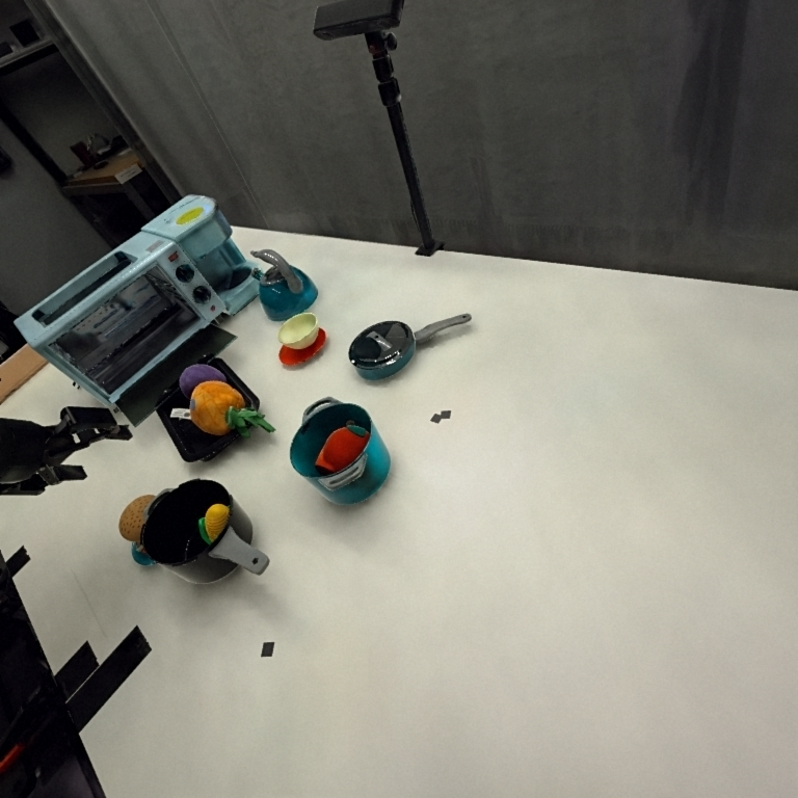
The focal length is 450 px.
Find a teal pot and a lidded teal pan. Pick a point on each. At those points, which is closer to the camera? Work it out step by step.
Teal pot: at (335, 413), depth ~ 61.7 cm
Lidded teal pan: at (394, 336), depth ~ 73.5 cm
Compare the depths: 61.7 < 73.5
Closer: teal pot
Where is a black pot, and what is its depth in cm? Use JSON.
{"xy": [233, 546], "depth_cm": 52.9}
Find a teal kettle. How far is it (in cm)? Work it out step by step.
Position in the image: (275, 307)
Opposite edges: (258, 287), (310, 277)
Apparent span = sqrt((310 - 258)**2 + (287 - 277)**2) = 53 px
Actual span ~ 10.8 cm
Depth = focal length * actual span / apparent span = 450 * 10.8 / 53 = 91.7 cm
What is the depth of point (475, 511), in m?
0.53
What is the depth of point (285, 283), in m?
0.91
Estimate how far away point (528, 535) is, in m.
0.49
